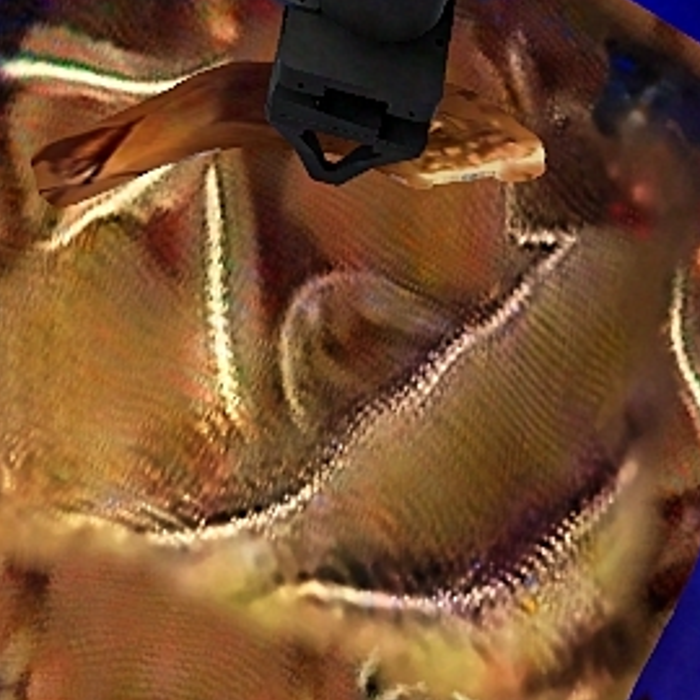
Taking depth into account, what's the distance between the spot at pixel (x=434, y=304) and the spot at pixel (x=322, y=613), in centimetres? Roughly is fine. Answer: ~18 cm.
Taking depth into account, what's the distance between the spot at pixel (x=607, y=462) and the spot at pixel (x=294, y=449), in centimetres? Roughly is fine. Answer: ~18 cm.
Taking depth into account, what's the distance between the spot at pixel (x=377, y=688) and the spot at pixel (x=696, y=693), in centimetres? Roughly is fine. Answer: ~18 cm.
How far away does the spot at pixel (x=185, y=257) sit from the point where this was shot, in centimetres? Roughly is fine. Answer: ~63 cm.
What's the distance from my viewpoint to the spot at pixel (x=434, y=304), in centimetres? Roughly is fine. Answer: ~61 cm.
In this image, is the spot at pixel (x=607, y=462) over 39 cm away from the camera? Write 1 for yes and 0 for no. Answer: 1
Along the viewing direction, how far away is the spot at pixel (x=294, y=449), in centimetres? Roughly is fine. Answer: ~62 cm.
